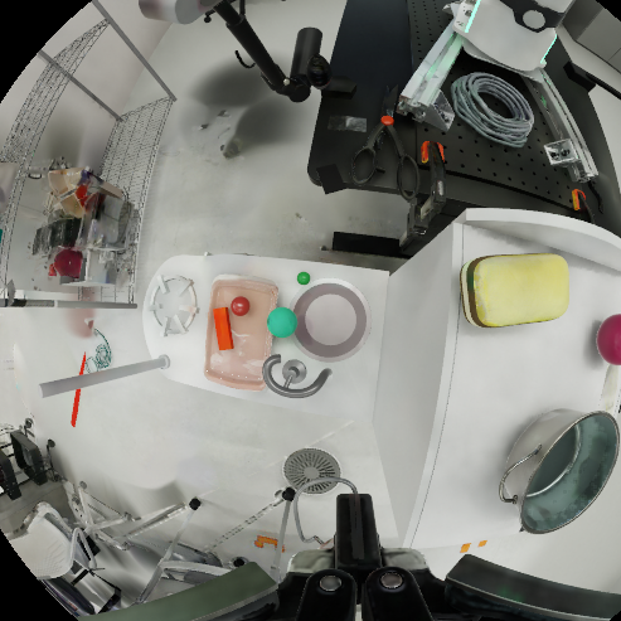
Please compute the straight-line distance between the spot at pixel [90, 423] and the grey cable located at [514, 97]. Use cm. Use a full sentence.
The vector from the spot at pixel [90, 423] to the grey cable located at [514, 97] has a length of 218.9 cm.

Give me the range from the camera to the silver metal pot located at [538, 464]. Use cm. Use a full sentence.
Relative to the camera, the silver metal pot located at [538, 464] sits at a depth of 12.7 cm.

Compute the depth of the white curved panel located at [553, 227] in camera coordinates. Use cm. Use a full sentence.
The white curved panel located at [553, 227] appears at a camera distance of 14.3 cm.

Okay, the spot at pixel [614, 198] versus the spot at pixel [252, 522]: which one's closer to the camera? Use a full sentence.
Checking the spot at pixel [614, 198] against the spot at pixel [252, 522], the one with less depth is the spot at pixel [614, 198].

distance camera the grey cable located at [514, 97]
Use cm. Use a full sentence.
The camera's distance to the grey cable located at [514, 97] comes out to 27.0 cm.

